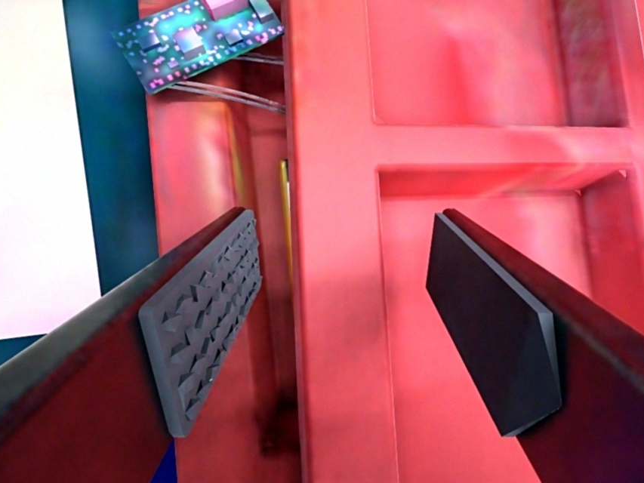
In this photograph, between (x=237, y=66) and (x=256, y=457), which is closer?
(x=256, y=457)

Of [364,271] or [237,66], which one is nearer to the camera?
[364,271]

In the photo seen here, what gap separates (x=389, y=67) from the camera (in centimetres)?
12.0

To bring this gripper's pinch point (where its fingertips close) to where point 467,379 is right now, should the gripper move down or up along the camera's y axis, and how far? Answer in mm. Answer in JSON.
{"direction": "down", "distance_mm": 49}

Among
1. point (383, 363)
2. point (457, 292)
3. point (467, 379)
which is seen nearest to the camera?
point (457, 292)

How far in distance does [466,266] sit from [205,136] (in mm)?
98

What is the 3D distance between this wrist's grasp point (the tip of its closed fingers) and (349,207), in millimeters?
13

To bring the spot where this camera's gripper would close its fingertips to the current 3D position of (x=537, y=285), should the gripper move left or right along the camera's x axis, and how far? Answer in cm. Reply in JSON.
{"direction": "right", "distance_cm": 2.6}

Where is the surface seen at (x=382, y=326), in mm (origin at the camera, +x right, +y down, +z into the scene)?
(18, 25, 89)

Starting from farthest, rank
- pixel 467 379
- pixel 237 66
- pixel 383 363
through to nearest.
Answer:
pixel 237 66 > pixel 467 379 > pixel 383 363

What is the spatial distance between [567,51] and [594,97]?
1.04 inches

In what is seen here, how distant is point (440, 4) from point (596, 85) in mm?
72

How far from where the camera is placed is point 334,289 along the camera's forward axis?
3.48 inches

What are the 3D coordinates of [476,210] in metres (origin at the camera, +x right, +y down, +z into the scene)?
(0.063, -0.013, 0.118)

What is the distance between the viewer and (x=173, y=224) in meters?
0.109

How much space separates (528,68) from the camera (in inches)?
5.02

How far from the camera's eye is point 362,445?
8.5 cm

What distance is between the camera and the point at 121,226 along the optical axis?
131mm

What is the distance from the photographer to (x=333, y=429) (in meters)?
0.085

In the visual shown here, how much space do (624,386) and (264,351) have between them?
0.357 ft

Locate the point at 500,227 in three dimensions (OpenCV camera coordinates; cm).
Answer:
(7.3, -0.6, 11.9)

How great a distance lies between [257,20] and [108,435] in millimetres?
124

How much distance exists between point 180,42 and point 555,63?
0.154 meters

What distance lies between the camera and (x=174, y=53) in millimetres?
105

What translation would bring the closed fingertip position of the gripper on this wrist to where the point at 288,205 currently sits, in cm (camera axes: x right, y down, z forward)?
(-2.1, -1.7, 3.7)

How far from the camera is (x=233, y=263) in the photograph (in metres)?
0.072

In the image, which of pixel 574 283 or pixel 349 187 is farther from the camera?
pixel 574 283
